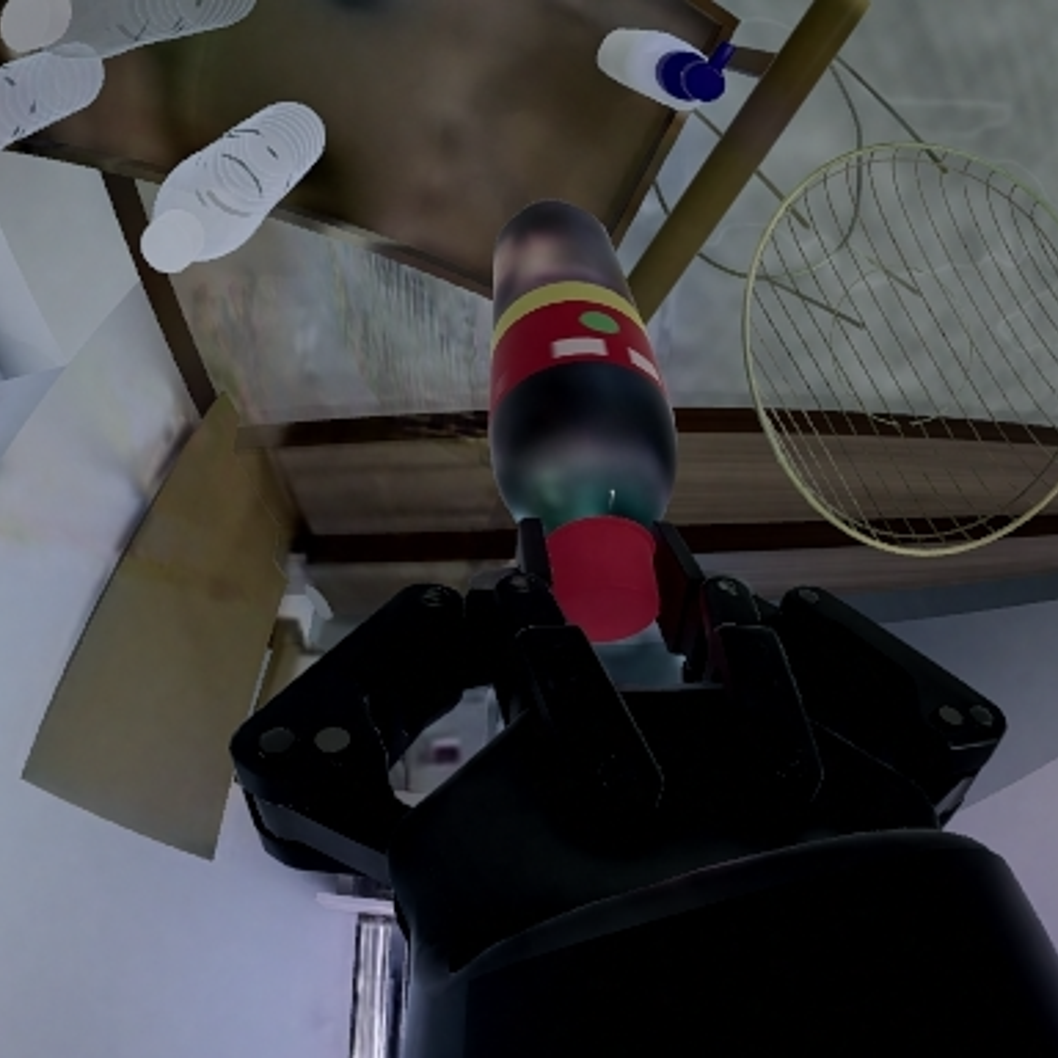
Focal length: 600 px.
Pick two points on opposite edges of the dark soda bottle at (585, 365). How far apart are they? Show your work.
Actual size ≈ 5.5 cm
Edge pixels: (490, 370), (655, 362)
Size in the image = √((655 − 490)² + (370 − 362)²) = 165 px
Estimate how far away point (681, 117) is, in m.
0.354
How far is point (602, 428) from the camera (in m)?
0.158
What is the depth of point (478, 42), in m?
0.331
